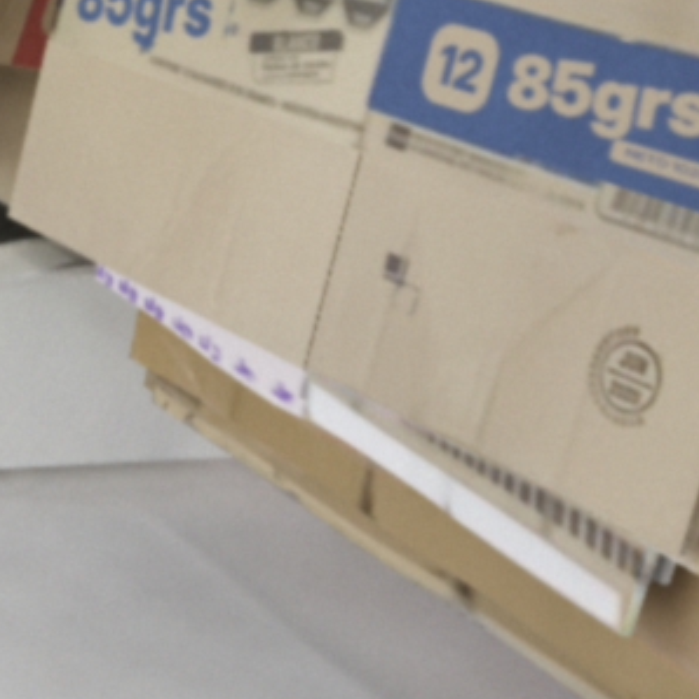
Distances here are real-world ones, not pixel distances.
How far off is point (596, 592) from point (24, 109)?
625mm

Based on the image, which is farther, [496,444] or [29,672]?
[29,672]

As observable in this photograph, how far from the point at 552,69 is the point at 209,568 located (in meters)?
0.515

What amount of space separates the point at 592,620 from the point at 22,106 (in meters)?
0.596

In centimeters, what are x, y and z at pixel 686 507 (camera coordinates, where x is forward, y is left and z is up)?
(60.1, -11.5, -5.4)

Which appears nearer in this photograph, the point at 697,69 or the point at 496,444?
the point at 697,69

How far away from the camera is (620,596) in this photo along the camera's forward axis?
0.656 m

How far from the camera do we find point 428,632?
3.525 ft

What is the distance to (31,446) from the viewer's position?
1.135 meters

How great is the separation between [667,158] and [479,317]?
101 millimetres

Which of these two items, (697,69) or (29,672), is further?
(29,672)

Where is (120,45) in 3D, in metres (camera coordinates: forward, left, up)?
(0.826, 0.113, 0.150)

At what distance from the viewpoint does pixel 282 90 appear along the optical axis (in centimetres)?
74.6

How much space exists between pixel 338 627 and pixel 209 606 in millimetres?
82

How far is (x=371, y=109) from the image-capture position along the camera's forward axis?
0.708 meters

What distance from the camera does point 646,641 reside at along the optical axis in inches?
27.87

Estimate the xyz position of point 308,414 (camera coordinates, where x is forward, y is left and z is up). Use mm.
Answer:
(788, 19, -30)

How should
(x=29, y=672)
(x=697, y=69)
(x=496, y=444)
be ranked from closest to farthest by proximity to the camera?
(x=697, y=69) → (x=496, y=444) → (x=29, y=672)

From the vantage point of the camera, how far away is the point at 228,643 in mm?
974

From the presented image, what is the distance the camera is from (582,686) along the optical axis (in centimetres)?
78.3

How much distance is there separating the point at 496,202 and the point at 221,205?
0.522 ft

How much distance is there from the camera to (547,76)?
64.6cm

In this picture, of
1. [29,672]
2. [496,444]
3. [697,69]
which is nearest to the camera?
[697,69]
